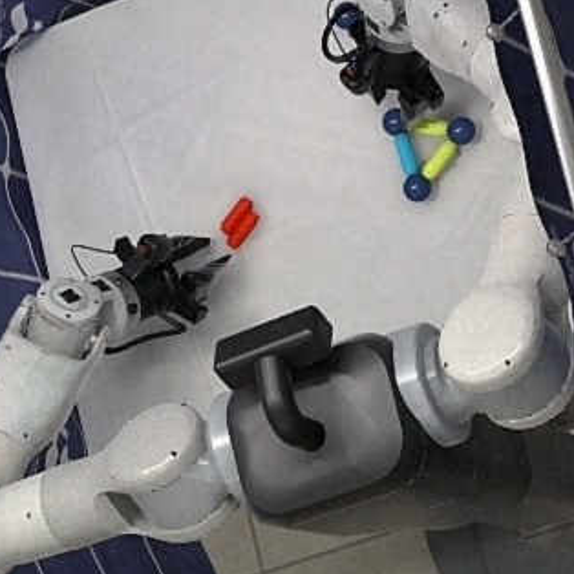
[INFO] the point at (128, 490) or the point at (77, 112) farther away: the point at (77, 112)
[INFO] the point at (324, 368) z-depth: 3.52 m
[INFO] the point at (172, 298) z-depth: 4.08 m
[INFO] d(the point at (463, 492), the point at (128, 490)): 0.35 m
[INFO] depth reading for the point at (370, 461): 3.48 m
[INFO] camera range to the point at (463, 492): 3.62 m
[INFO] the point at (282, 207) to the point at (324, 368) straight line: 0.68 m
